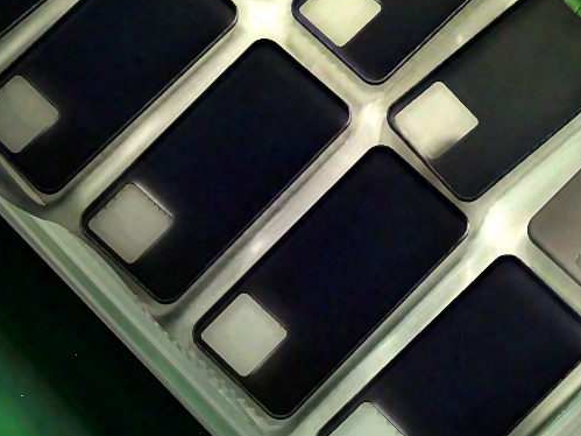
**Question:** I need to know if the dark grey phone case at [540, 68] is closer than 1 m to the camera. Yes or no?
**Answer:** No.

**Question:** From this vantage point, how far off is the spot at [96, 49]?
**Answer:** 1.68 m.

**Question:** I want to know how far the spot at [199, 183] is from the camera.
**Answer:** 1.65 m.

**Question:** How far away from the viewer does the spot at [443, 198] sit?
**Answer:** 1.64 m.

